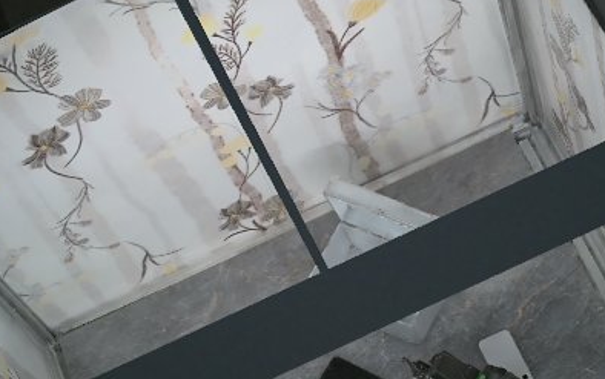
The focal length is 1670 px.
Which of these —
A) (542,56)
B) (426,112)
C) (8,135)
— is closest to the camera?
(8,135)

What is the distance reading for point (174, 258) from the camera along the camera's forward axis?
12.188ft

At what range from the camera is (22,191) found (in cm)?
330.4

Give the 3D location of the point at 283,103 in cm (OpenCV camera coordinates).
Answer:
(-3.9, -17.6, 340.8)

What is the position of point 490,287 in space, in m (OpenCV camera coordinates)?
(0.399, 0.208, 3.527)

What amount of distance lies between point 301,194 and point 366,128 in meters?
0.23

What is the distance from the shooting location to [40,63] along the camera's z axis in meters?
3.02

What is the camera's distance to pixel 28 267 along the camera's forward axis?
352.8 centimetres

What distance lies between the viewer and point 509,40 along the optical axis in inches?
136.11

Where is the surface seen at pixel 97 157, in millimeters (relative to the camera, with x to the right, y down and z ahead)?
(-406, -64, 3313)

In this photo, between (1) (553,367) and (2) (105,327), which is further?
(2) (105,327)

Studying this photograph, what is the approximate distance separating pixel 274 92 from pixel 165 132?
0.23 meters

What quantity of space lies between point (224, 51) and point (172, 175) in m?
0.38

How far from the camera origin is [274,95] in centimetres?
337.4

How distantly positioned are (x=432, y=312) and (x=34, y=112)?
0.94 m

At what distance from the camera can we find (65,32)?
2978 mm

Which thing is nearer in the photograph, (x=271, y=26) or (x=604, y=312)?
(x=271, y=26)

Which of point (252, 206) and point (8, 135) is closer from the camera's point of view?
point (8, 135)

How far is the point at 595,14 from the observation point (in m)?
2.74

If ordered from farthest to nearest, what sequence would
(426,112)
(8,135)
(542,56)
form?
(426,112) → (542,56) → (8,135)

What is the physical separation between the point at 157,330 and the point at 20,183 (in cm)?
55.2

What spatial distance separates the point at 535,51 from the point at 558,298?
1.700 feet

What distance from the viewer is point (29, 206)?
335.6cm
